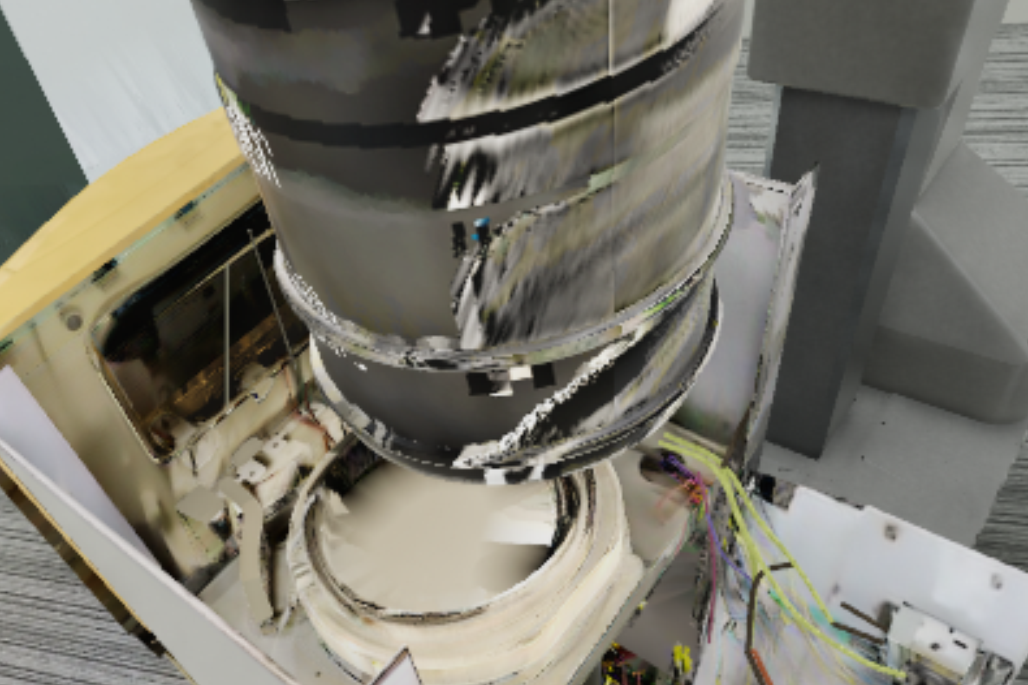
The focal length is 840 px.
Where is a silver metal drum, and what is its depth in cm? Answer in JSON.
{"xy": [573, 225], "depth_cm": 21.2}
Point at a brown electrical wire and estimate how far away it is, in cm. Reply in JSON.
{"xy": [753, 657], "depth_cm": 51.1}
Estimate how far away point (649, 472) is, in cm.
54.3
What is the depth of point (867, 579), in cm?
48.1
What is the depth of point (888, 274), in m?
0.913
